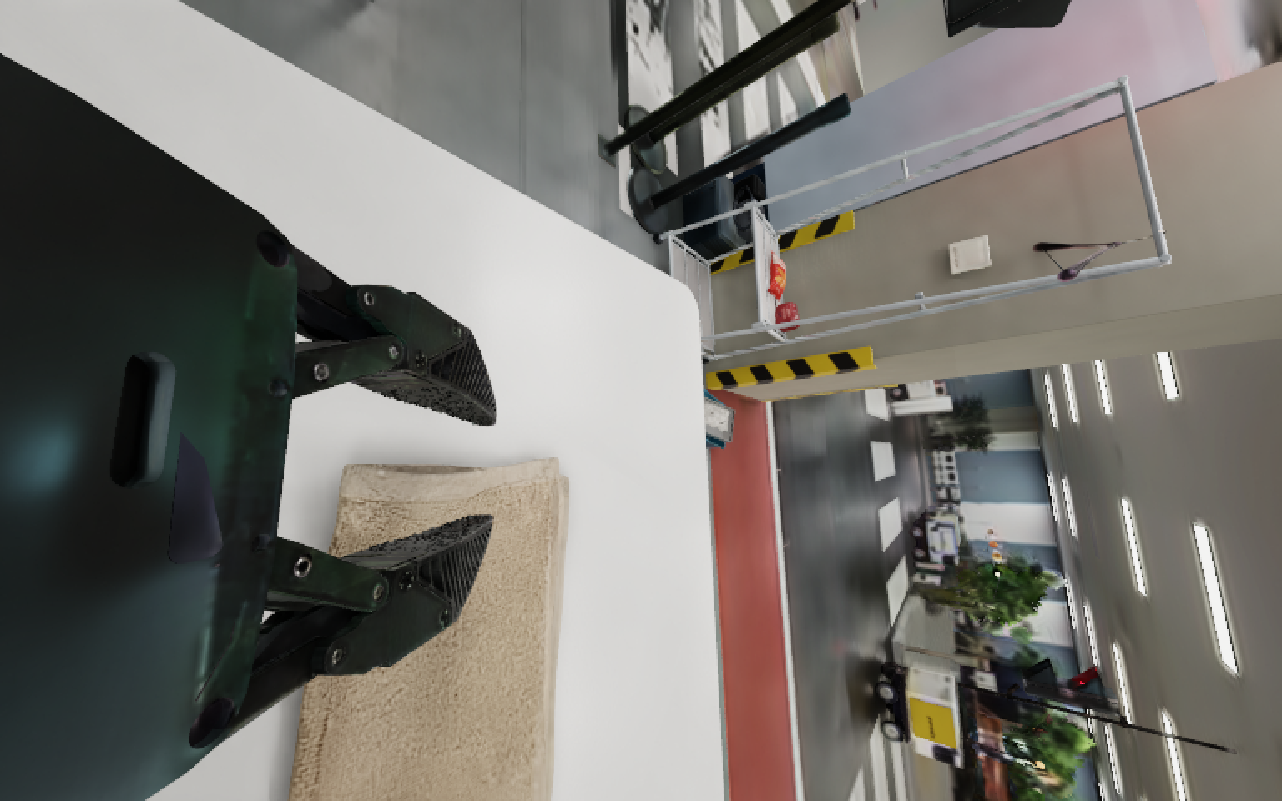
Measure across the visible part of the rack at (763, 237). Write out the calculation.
Actual span ≈ 59.2 cm
Opposite edges: (890, 157), (942, 311)
Span in the image = √((942 − 890)² + (311 − 157)²) = 163 px
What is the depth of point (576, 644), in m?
0.351
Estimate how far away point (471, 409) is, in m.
0.172
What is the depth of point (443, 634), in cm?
26.2
